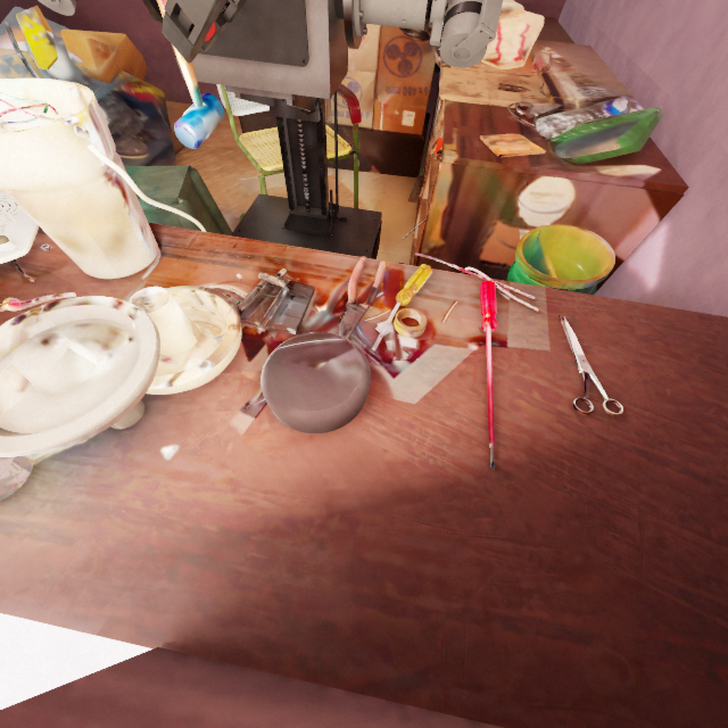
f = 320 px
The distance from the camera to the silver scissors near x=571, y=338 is 509 mm.
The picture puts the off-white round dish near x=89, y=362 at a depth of 315 mm.
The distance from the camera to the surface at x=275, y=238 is 1138 mm.
